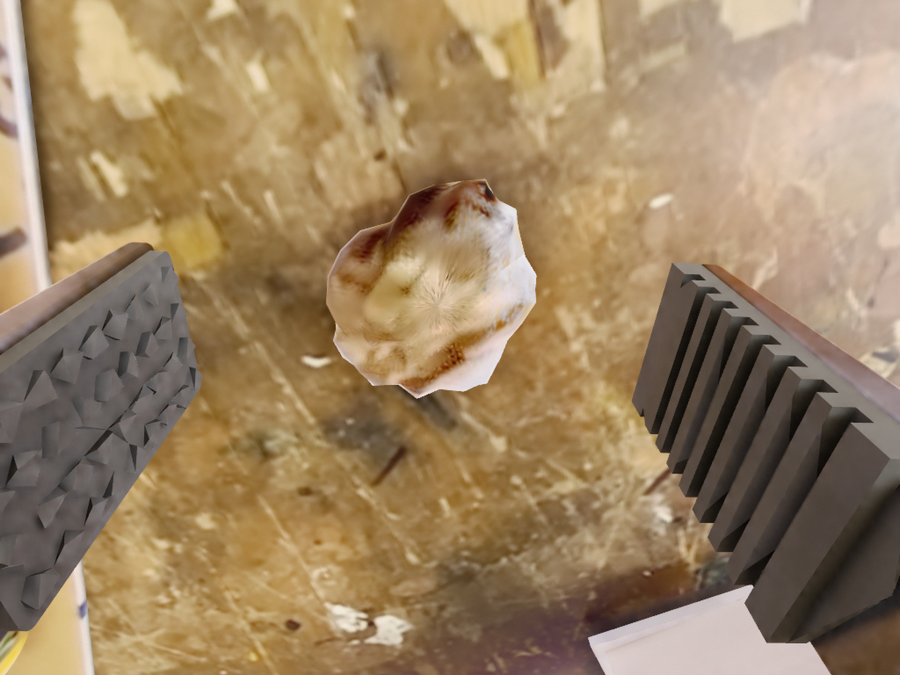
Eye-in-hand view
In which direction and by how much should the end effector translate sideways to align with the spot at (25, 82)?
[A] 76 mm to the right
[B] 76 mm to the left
B
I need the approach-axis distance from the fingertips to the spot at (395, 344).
18 mm
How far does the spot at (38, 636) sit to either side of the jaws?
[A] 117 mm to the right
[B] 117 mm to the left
B
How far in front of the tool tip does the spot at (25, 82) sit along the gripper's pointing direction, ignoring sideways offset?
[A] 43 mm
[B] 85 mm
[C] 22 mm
A
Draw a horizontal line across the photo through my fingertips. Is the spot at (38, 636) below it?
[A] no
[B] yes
B
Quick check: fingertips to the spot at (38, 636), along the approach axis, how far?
20 mm
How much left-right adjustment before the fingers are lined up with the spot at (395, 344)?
7 mm to the left
